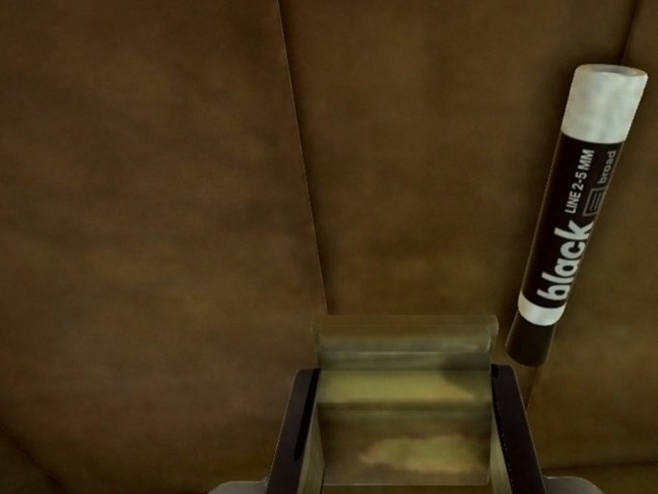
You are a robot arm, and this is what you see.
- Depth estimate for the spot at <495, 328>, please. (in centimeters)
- 8.5 centimeters or so.
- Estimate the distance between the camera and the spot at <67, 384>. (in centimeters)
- The depth is 21.1 centimeters.
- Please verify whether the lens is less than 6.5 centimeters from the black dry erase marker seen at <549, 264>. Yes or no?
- no
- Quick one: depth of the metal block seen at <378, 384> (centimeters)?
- Looks like 9.6 centimeters.
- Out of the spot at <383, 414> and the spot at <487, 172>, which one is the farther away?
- I'd go with the spot at <487, 172>.
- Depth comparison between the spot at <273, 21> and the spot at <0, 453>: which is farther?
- The spot at <0, 453> is the more distant one.
